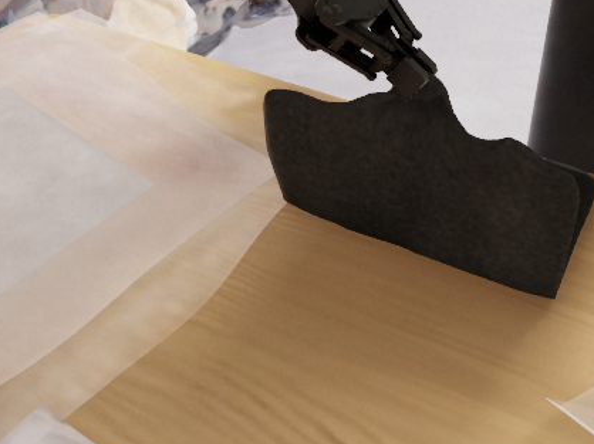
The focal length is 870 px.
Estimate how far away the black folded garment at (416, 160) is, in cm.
54.0
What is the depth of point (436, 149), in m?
0.538
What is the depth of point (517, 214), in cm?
53.0
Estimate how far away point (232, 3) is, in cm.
202.3
